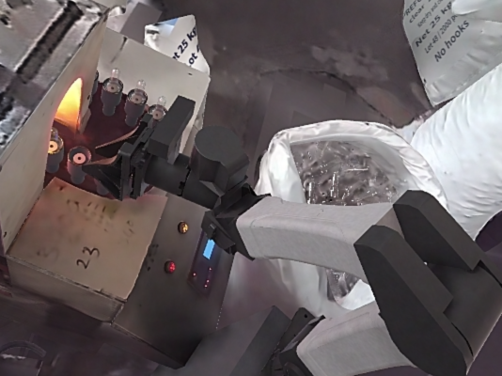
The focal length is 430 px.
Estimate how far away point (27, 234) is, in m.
0.69
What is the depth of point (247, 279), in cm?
107.5
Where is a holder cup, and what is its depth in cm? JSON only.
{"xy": [110, 104], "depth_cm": 84.6}
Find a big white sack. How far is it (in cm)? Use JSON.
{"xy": [276, 179], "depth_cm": 92.5}
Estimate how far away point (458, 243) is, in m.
0.36
